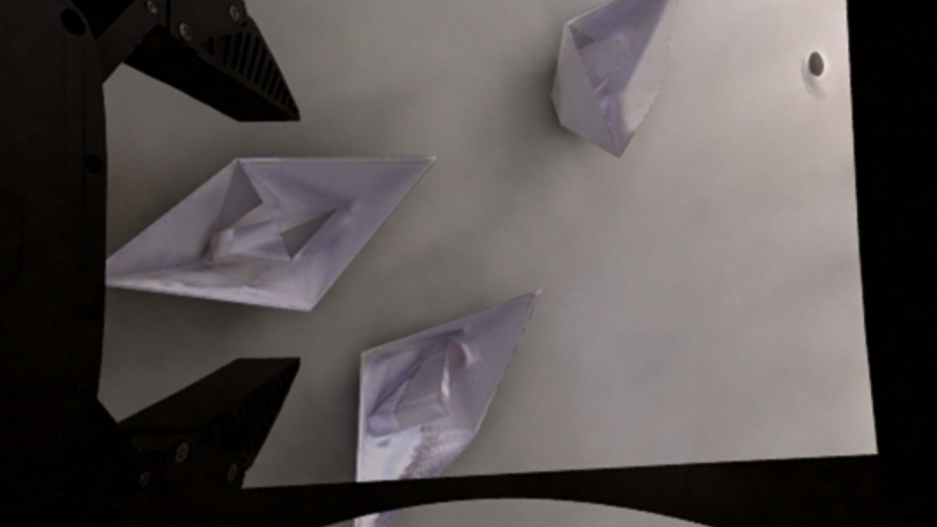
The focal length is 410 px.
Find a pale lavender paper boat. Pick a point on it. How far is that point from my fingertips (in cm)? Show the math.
Where the fingertips would meet: at (292, 238), depth: about 20.1 cm
Pale lavender paper boat: at (197, 251), depth: about 22.5 cm
Ahead = object depth - fingertip depth = 22.5 - 20.1 = 2.4 cm
Right of the fingertips: about -6.4 cm
Down from the fingertips: about 0.8 cm
Straight-line distance = sqrt(ahead^2 + right^2 + down^2) = sqrt(2.4^2 + (-6.4)^2 + 0.8^2) = 6.9 cm
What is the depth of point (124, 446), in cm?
8.8
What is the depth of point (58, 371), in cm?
6.1
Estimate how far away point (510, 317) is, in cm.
26.0
